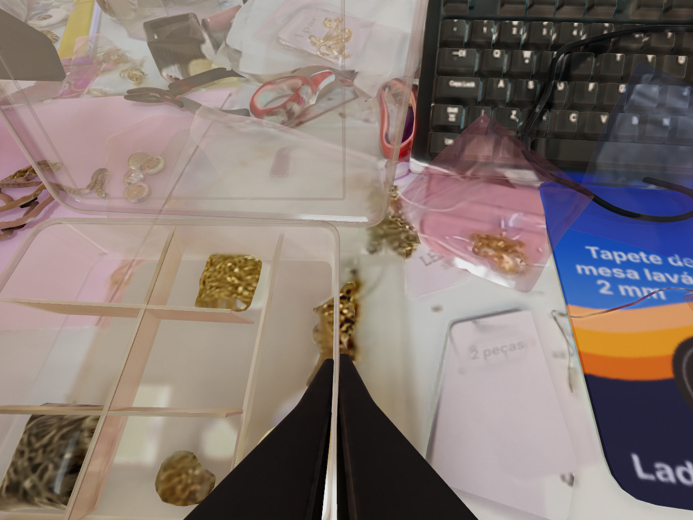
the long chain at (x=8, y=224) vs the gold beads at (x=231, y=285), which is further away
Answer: long chain
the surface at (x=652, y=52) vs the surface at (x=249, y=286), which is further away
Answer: surface at (x=652, y=52)
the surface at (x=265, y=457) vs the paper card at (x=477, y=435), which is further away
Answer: paper card at (x=477, y=435)
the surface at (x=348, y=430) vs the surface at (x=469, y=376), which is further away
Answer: surface at (x=469, y=376)
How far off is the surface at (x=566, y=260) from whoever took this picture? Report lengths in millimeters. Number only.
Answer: 183
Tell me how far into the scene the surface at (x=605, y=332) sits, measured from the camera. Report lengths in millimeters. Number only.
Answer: 161
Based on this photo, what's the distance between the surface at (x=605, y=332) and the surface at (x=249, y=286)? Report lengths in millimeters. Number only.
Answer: 192
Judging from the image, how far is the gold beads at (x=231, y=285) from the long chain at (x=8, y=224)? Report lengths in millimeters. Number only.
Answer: 177
